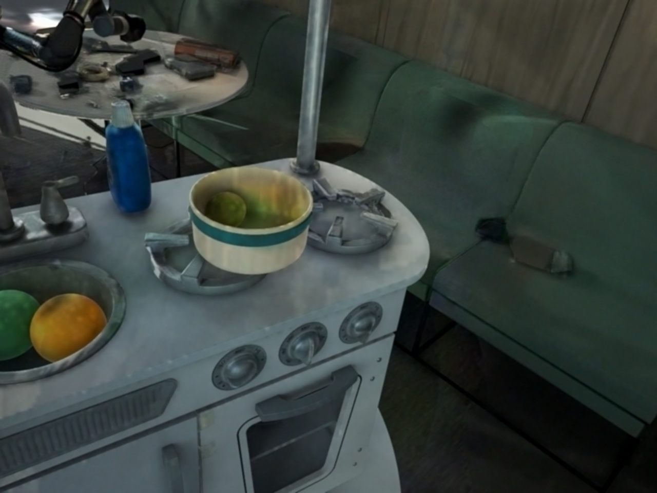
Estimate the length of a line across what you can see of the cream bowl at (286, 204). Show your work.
Physical size ≈ 11.6 cm
Edge pixels: (191, 220), (311, 220)
Apparent size = 311 − 191 = 120 px
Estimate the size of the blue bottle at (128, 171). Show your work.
Physical size ≈ 9.9 cm
Edge pixels: (123, 128), (133, 212)
Apparent size = √((133 − 123)² + (212 − 128)²) = 85 px
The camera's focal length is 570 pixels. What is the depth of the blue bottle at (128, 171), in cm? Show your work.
Distance from the camera = focal length × physical size / apparent size = 570 × 9.9 / 85 = 66.4 cm
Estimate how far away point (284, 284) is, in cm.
60.5
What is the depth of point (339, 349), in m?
0.649
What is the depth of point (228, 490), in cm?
68.3
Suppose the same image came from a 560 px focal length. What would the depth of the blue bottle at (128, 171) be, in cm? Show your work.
Distance from the camera = focal length × physical size / apparent size = 560 × 9.9 / 85 = 65.2 cm
